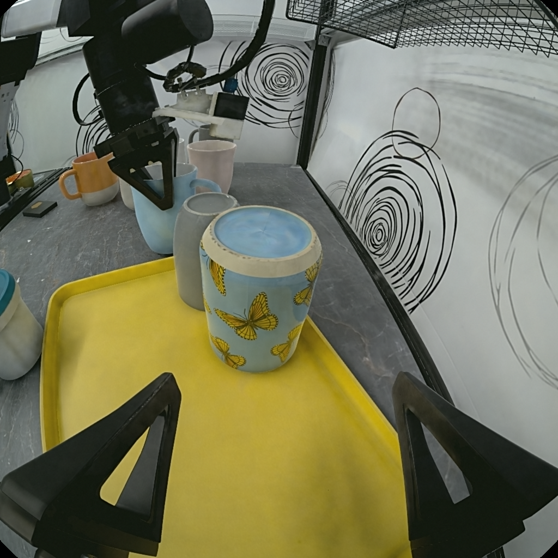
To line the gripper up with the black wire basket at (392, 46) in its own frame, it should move 14.3 centimeters right and 23.8 centimeters up.
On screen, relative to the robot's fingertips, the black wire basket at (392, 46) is higher.
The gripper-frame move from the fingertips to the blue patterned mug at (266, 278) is 0.9 centimeters left, 1.5 centimeters up and 6.4 centimeters forward.
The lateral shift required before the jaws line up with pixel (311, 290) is 2.0 centimeters right.
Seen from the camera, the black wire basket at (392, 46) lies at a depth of 22.1 centimeters.
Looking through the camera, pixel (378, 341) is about 26.2 centimeters away.
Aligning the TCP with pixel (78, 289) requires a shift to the left.
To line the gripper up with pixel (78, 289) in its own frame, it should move 23.7 centimeters left and 4.5 centimeters down.
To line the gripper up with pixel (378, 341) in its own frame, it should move 10.4 centimeters right and 10.0 centimeters down.
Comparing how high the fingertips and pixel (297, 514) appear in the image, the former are higher.
